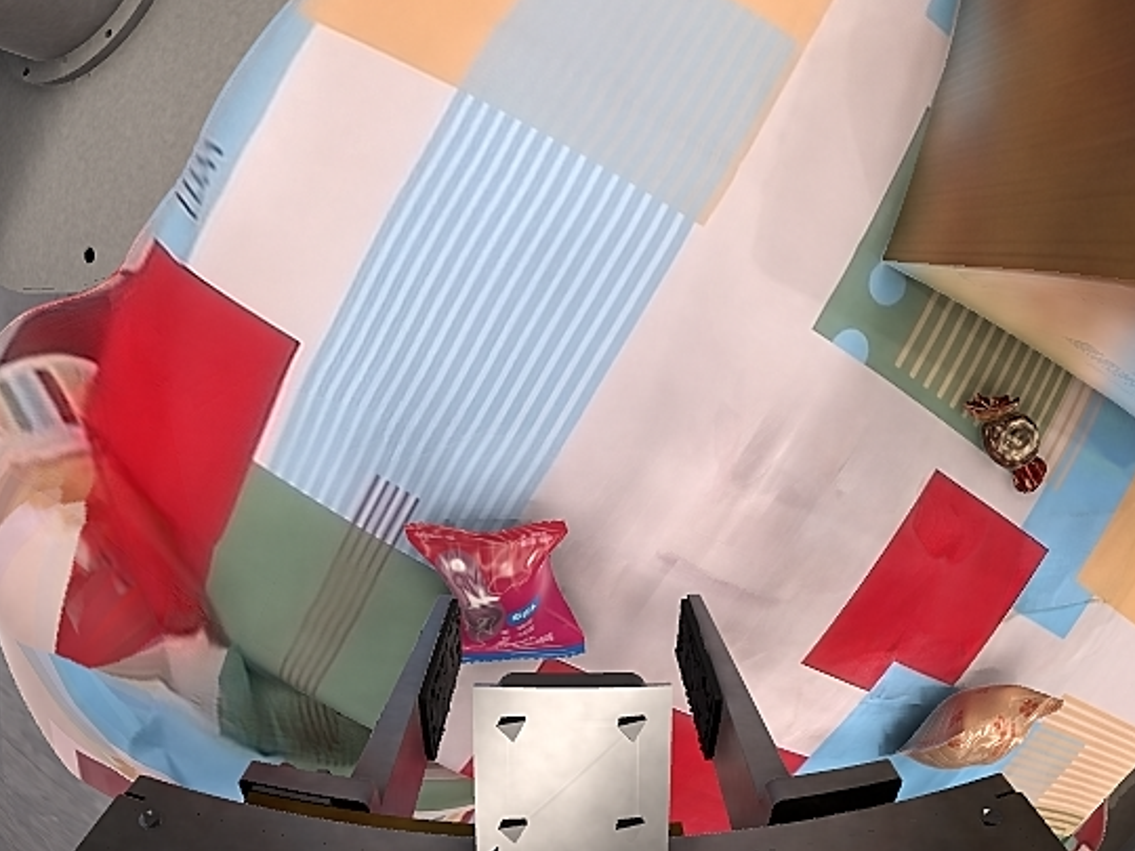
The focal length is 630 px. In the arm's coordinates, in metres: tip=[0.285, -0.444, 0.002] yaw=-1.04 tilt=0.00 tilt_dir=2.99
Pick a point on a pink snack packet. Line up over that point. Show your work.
Pink snack packet: at (490, 564)
Where the gripper would land: (569, 548)
Error right in the image ≈ -0.029 m
Error up in the image ≈ 0.009 m, ignoring height (the point only appears below the landing spot because of the viewpoint)
Image right, in the arm's axes = (cos(yaw), sin(yaw)) = (cos(-1.04), sin(-1.04)) = (0.506, -0.862)
Image up, in the arm's axes = (-sin(yaw), cos(yaw)) = (0.862, 0.506)
Move = error right · image right + error up · image up = -0.029 · (0.506, -0.862) + 0.009 · (0.862, 0.506) = (-0.007, 0.030) m
Target = tip + move = (0.285, -0.444) + (-0.007, 0.030) = (0.278, -0.414) m
Length of the move = √((-0.007)² + 0.030²) = 0.031 m
Lined up before the move (within 0.02 m)? 0.031 ≥ 0.02, so no
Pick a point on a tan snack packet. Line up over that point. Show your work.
Tan snack packet: at (972, 719)
Where the gripper would land: (569, 548)
Error right in the image ≈ 0.187 m
Error up in the image ≈ -0.086 m
Image right, in the arm's axes = (cos(yaw), sin(yaw)) = (cos(-1.04), sin(-1.04)) = (0.506, -0.862)
Image up, in the arm's axes = (-sin(yaw), cos(yaw)) = (0.862, 0.506)
Move = error right · image right + error up · image up = 0.187 · (0.506, -0.862) + (-0.086) · (0.862, 0.506) = (0.020, -0.205) m
Target = tip + move = (0.285, -0.444) + (0.020, -0.205) = (0.305, -0.649) m
Length of the move = √(0.020² + (-0.205)²) = 0.206 m
Lined up before the move (within 0.02 m)? 0.206 ≥ 0.02, so no
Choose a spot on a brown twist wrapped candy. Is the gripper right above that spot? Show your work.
Brown twist wrapped candy: at (1005, 440)
Where the gripper would land: (569, 548)
Error right in the image ≈ 0.187 m
Error up in the image ≈ 0.044 m
Image right, in the arm's axes = (cos(yaw), sin(yaw)) = (cos(-1.04), sin(-1.04)) = (0.506, -0.862)
Image up, in the arm's axes = (-sin(yaw), cos(yaw)) = (0.862, 0.506)
Move = error right · image right + error up · image up = 0.187 · (0.506, -0.862) + 0.044 · (0.862, 0.506) = (0.133, -0.139) m
Target = tip + move = (0.285, -0.444) + (0.133, -0.139) = (0.418, -0.583) m
Length of the move = √(0.133² + (-0.139)²) = 0.192 m
Lined up (within 0.02 m)? 0.192 ≥ 0.02, so no
